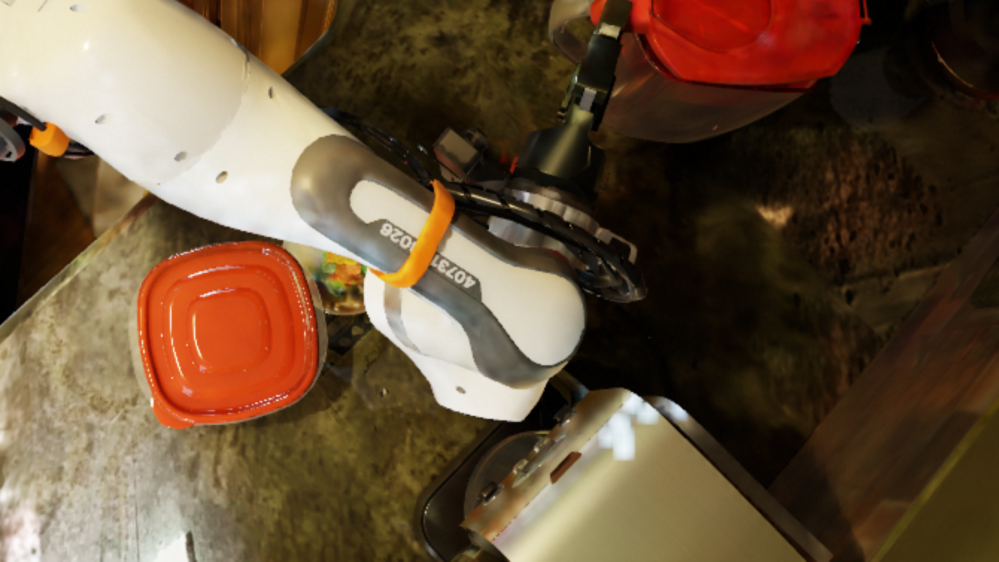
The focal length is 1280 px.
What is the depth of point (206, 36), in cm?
77.8
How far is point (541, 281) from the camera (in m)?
0.87
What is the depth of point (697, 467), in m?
0.93
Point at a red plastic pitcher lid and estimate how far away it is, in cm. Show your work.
Location: (798, 17)
Opposite edges: (590, 7), (866, 7)
Size in pixels = 866 - 590 = 276 px
Physical size: about 23.4 cm
Distance from the camera = focal length * physical size / size in pixels = 1280 * 23.4 / 276 = 108.5 cm
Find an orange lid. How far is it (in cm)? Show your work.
Location: (240, 339)
Opposite edges: (140, 349), (315, 314)
Size in pixels = sqrt((315 - 140)^2 + (349 - 314)^2) = 178 px
Physical size: about 15.9 cm
Distance from the camera = focal length * physical size / size in pixels = 1280 * 15.9 / 178 = 114.3 cm
